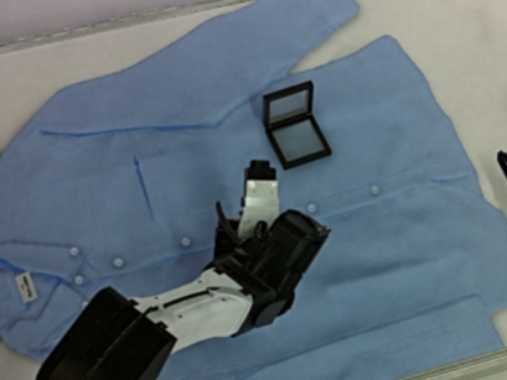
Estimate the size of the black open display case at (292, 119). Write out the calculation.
Physical size ≈ 10.7 cm
Endpoints: (282, 89), (307, 163)
Size in the image = √((307 − 282)² + (163 − 89)²) = 78 px
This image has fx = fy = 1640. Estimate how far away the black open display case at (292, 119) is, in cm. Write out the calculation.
Distance from the camera = focal length × physical size ÷ size in the image = 1640 × 10.7 ÷ 78 = 225.0 cm
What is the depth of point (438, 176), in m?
2.217
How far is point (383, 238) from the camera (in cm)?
216.3
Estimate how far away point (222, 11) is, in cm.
233.5
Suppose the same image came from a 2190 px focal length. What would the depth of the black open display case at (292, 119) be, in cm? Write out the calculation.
Distance from the camera = focal length × physical size ÷ size in the image = 2190 × 10.7 ÷ 78 = 300.4 cm
